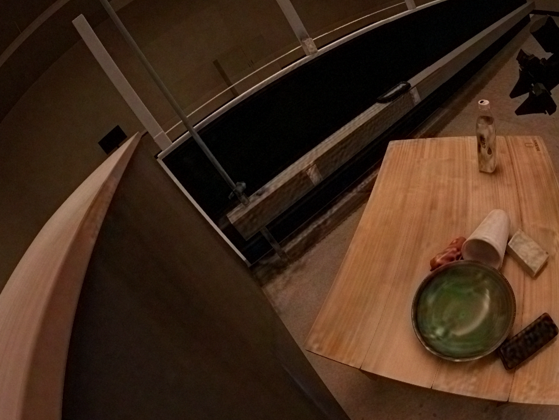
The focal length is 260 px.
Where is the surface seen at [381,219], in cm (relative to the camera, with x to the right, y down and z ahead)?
(28.3, 2.6, 69.5)

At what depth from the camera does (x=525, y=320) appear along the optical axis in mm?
314

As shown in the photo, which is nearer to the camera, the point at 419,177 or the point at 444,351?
the point at 444,351

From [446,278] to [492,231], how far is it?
0.136 meters

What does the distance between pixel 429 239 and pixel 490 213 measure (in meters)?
0.165

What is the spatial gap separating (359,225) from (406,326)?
1.083 ft

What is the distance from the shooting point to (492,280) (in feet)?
1.277

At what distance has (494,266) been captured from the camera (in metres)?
0.413

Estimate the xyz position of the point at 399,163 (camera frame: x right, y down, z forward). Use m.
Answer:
(0.404, -0.155, 0.820)

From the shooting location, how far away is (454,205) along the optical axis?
0.593 metres

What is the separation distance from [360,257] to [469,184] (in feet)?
1.255

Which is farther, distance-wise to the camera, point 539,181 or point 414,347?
point 539,181

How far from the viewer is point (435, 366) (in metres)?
0.366

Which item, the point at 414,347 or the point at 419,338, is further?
the point at 414,347

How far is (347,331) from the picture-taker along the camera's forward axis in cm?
51.6

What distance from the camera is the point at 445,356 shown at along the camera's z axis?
0.335 metres

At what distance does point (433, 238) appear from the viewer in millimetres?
564
